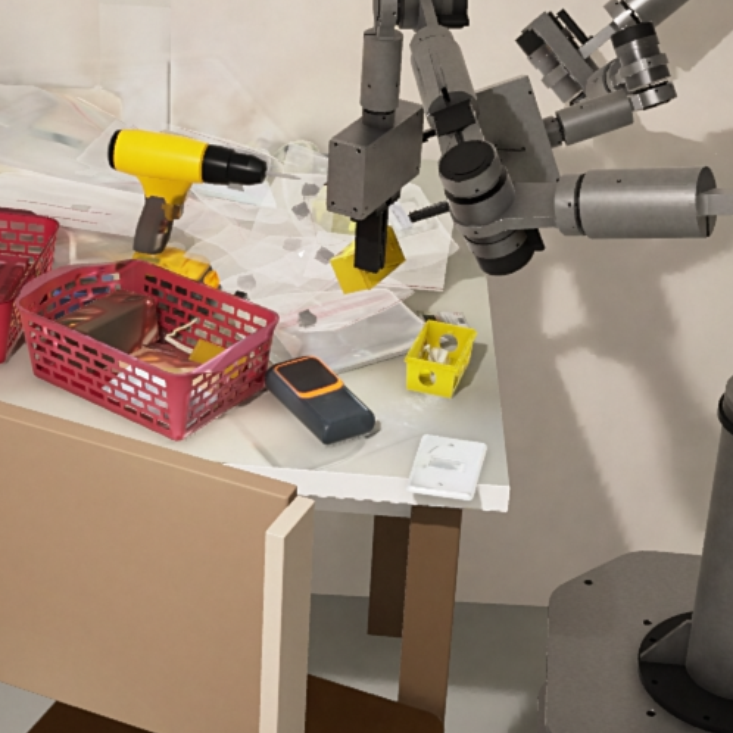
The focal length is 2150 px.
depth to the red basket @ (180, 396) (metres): 2.27
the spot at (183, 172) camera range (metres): 2.47
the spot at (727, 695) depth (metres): 2.66
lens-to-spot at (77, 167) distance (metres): 2.74
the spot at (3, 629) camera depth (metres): 2.00
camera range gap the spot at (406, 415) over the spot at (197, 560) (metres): 0.51
